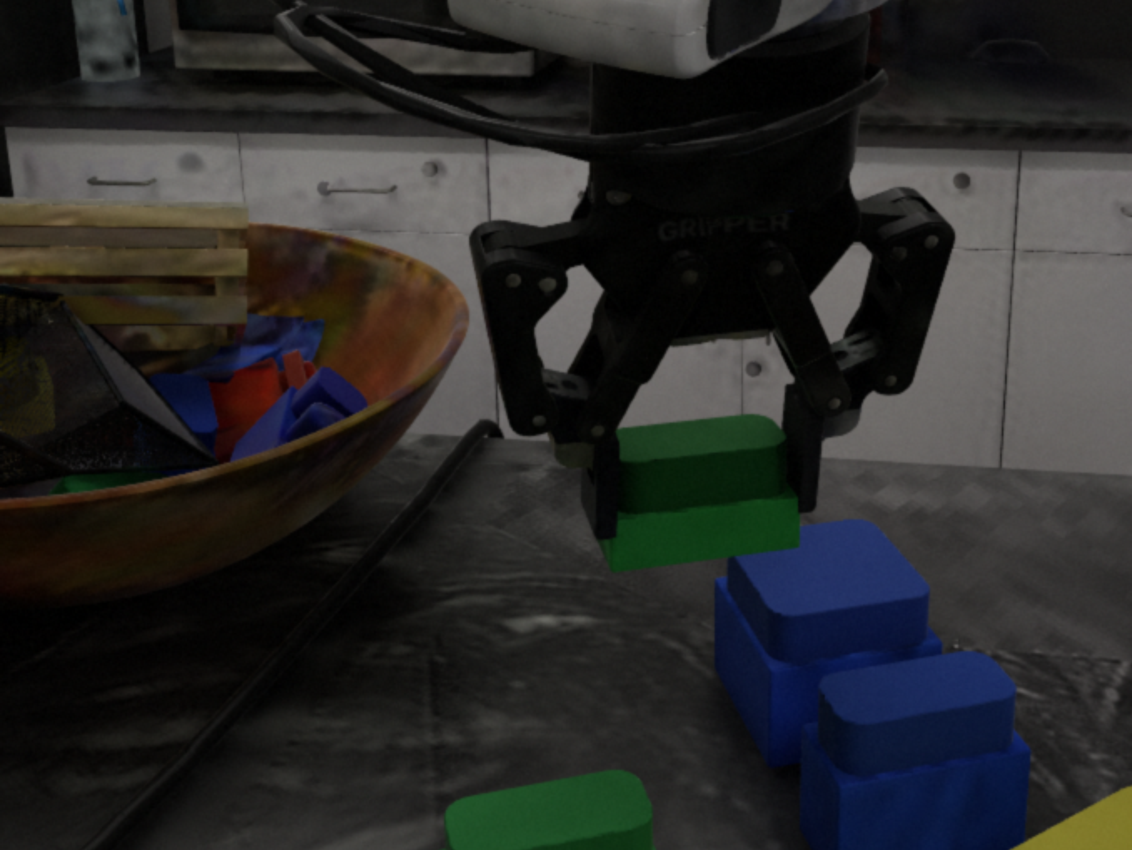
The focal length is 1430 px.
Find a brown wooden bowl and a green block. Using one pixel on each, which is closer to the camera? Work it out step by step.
Brown wooden bowl: pixel (219, 521), depth ≈ 53.0 cm
Green block: pixel (690, 476), depth ≈ 44.9 cm
Compare the depths: 44.9 < 53.0
Closer to the camera: green block
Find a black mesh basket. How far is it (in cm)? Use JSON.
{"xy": [172, 428], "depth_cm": 59.1}
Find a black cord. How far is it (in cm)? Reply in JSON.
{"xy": [111, 830], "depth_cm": 44.1}
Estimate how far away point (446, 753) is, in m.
0.495
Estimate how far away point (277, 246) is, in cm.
78.7
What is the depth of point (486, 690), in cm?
53.1
